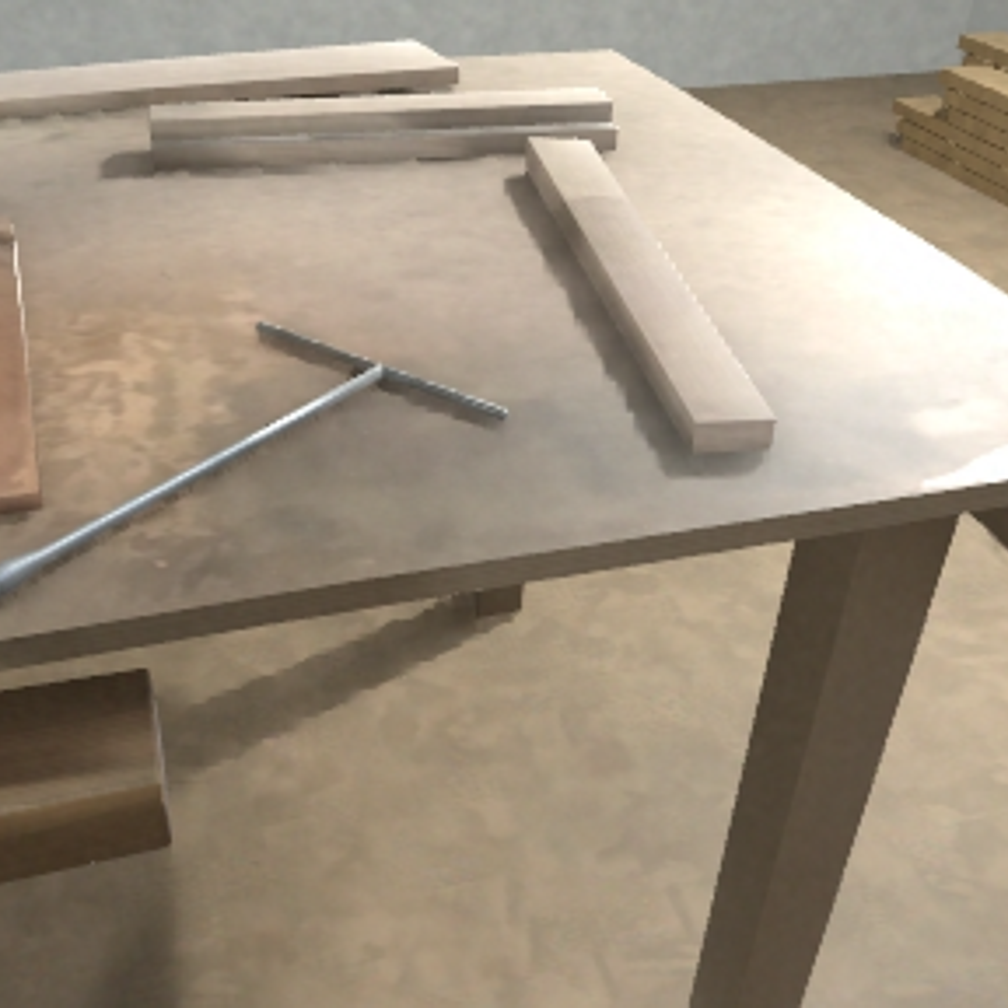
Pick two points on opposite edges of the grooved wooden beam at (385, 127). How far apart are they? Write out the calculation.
Real size ~ 42.3 cm
Edges: (151, 138), (611, 117)
Size in pixels = sqrt((611 - 151)**2 + (138 - 117)**2) = 460 px
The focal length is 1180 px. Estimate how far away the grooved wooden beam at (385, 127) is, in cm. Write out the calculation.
Depth = focal length * real size / size in pixels = 1180 * 42.3 / 460 = 108.5 cm
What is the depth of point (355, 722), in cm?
156.9
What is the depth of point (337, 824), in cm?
142.8
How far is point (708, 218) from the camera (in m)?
0.975
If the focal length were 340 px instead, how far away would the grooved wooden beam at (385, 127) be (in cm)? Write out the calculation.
Depth = focal length * real size / size in pixels = 340 * 42.3 / 460 = 31.3 cm
